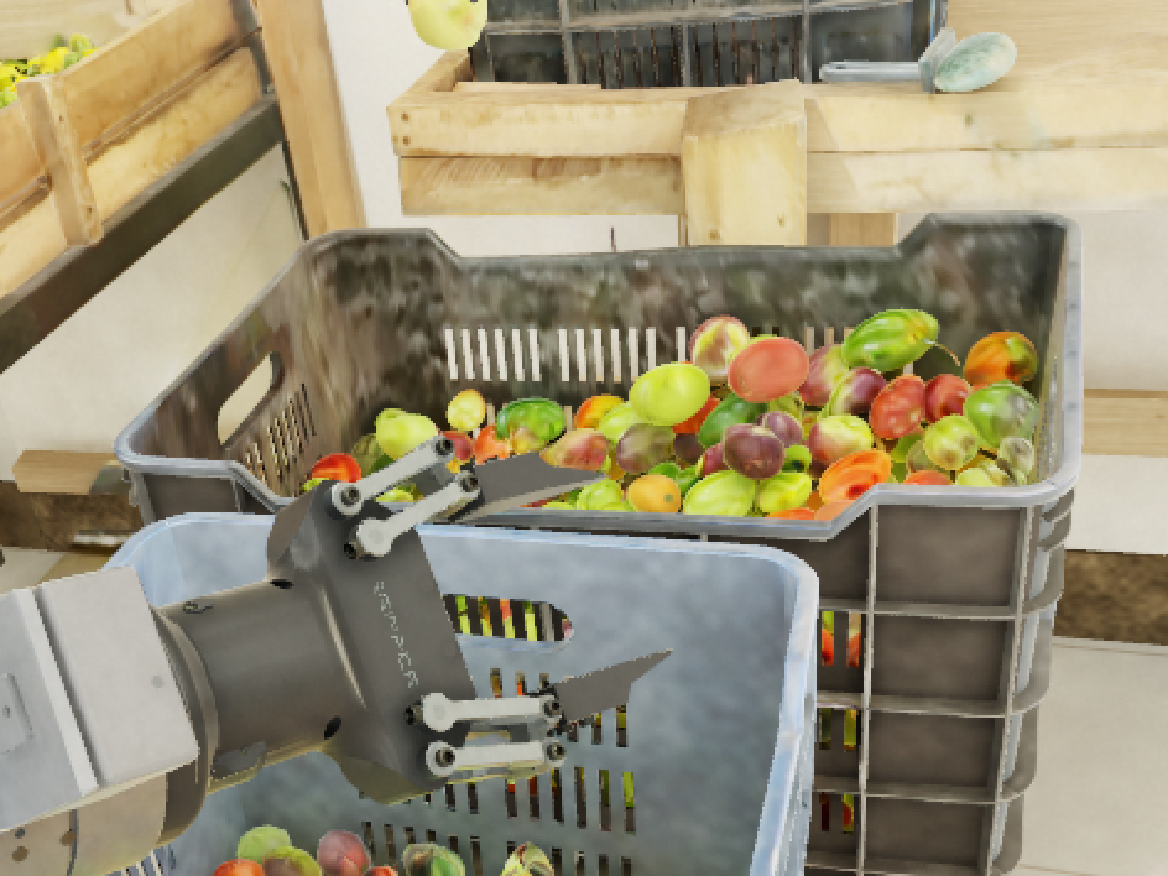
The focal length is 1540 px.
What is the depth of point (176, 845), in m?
0.96
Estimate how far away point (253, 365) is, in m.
1.16
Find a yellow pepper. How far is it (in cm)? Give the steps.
Pixel: (436, 25)
Opposite edges: (408, 7), (487, 7)
Span in pixels = 487 − 408 = 79 px
Physical span ≈ 2.9 cm
Depth = focal length × physical span ÷ span in pixels = 1540 × 2.9 ÷ 79 = 56.5 cm
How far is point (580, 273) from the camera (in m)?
1.21
